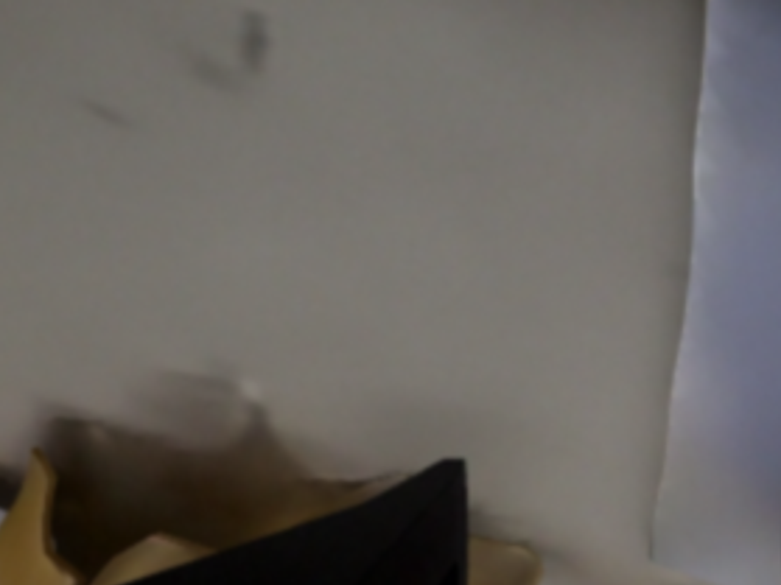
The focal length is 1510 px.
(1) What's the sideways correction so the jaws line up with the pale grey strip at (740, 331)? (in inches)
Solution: In the left-right direction, the pale grey strip at (740, 331) is displaced from the claw by 0.7 inches right.
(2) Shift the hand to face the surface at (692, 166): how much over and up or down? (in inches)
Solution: The horizontal and vertical correction to target the surface at (692, 166) is 0.4 inches right and 1.3 inches up.
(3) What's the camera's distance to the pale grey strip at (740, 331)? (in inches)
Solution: From the look of it, the pale grey strip at (740, 331) is 8.7 inches from the camera.
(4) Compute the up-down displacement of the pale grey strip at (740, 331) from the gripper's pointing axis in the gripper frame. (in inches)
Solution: The gripper's vertical error to the pale grey strip at (740, 331), expressed in its own frame, is 0.2 inches up.
